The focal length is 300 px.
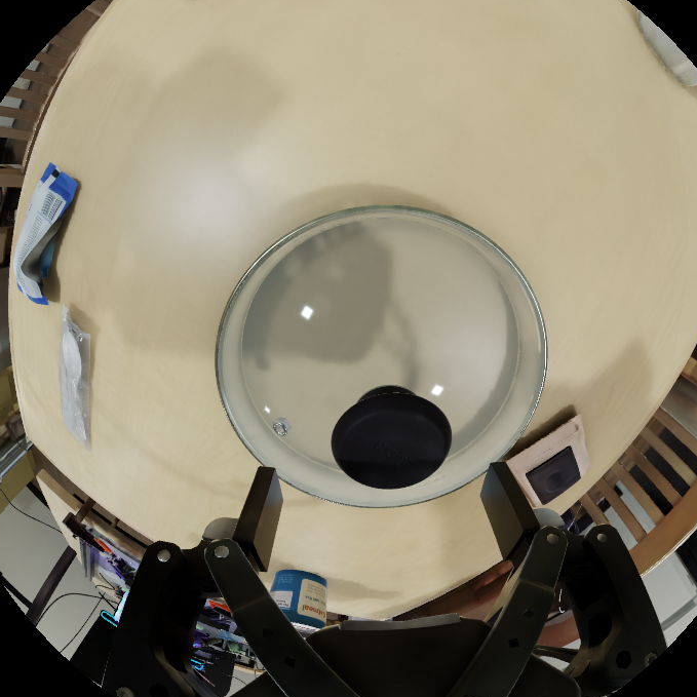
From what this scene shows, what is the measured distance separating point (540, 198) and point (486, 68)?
0.319 feet

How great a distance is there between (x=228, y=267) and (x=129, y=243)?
90 millimetres

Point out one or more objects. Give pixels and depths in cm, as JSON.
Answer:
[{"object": "clear glass lid", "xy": [385, 299], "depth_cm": 13.3}, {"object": "plastic cutlery", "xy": [71, 407], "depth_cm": 22.6}, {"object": "chair", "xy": [694, 374], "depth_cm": 25.6}, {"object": "pink rectangular slab", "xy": [557, 462], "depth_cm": 20.9}]

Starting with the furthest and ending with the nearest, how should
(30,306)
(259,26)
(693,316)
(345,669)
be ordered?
(30,306)
(693,316)
(259,26)
(345,669)

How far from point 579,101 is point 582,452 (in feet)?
0.987

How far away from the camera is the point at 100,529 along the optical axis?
34.1 cm

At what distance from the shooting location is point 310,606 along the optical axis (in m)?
0.266

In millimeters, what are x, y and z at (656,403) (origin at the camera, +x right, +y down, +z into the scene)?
(343, 66, 201)

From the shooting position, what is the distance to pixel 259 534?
0.268ft

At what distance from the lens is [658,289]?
158 millimetres

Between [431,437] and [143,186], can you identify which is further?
[143,186]

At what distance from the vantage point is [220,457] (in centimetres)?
23.9

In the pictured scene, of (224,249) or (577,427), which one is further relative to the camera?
(577,427)

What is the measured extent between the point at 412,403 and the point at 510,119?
0.185 meters

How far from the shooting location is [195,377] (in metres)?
0.209

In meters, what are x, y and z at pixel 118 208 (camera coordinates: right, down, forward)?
(-0.176, -0.104, 0.162)

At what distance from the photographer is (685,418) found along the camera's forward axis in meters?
0.684

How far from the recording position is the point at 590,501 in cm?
39.7
